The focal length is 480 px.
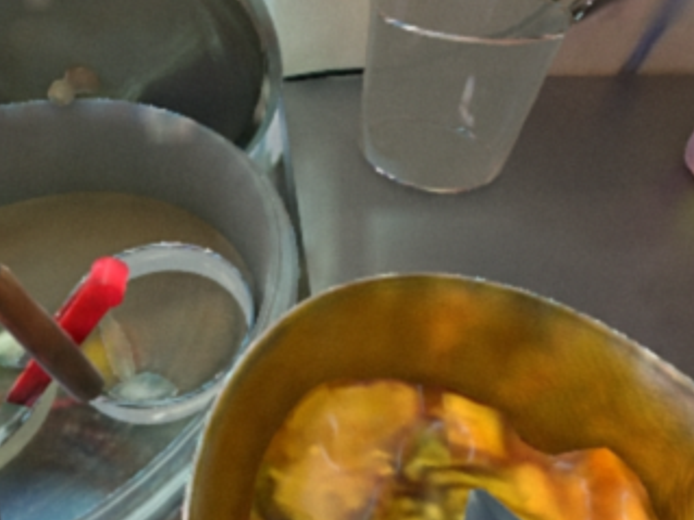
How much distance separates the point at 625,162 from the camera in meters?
0.53

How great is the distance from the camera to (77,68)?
438mm

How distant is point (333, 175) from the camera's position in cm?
45.5

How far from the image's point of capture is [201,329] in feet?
1.38

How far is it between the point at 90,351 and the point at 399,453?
10.63 inches

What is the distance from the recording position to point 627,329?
0.38m

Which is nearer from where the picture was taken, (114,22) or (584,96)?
(114,22)

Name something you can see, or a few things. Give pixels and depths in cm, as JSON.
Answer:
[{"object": "strainer", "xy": [11, 301], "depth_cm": 19.3}]

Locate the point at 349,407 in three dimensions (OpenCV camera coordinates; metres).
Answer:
(-0.005, 0.071, 0.266)

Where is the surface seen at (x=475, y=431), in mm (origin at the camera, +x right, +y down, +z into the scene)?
(55, 78, 270)

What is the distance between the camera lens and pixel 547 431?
0.950ft

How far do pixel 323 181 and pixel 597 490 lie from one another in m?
0.28

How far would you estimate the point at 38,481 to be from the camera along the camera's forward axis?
317 millimetres

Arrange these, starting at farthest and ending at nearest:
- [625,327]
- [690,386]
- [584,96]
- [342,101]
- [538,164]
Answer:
1. [584,96]
2. [342,101]
3. [538,164]
4. [625,327]
5. [690,386]

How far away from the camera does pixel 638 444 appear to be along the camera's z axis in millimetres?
260

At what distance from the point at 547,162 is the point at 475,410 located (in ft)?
1.04

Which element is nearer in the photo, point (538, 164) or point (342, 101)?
point (538, 164)

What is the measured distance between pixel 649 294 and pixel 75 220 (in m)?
0.52
